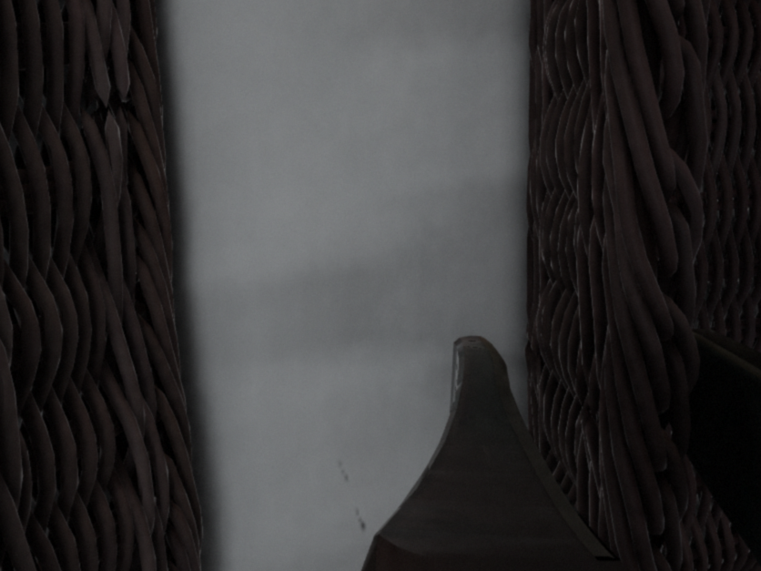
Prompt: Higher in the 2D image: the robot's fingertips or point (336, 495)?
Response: In the 2D image, the robot's fingertips appear higher than point (336, 495).

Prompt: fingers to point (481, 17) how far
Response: The fingertips are 0.098 metres from point (481, 17).

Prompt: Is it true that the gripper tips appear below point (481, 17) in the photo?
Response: Yes.

